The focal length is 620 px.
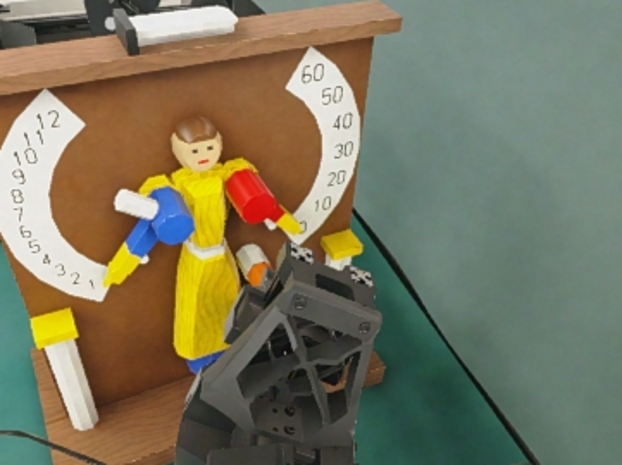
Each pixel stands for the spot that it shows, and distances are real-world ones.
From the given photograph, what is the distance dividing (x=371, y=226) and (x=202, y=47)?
356 millimetres

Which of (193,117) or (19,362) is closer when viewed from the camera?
(193,117)

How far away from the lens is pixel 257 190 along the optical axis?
0.33 m

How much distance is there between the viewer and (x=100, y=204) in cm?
32.3

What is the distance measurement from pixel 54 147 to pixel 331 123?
0.497 feet

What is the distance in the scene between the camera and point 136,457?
391 mm

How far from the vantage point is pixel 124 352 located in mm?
398

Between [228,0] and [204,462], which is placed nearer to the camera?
[204,462]

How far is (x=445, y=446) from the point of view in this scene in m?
0.43

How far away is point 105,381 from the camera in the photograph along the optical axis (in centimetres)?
40.7

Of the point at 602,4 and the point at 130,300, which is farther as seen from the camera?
the point at 130,300

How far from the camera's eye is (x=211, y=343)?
0.40 meters

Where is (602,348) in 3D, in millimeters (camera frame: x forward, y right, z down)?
(361, 170, 68)

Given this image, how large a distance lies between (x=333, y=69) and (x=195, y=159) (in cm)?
9.0

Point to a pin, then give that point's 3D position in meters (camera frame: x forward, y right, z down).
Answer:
(123, 202), at (0.297, -0.091, -0.014)

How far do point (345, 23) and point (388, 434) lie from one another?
28.1 centimetres

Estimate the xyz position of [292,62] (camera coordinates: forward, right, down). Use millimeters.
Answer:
(324, -10, -88)

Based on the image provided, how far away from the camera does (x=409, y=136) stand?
533 millimetres
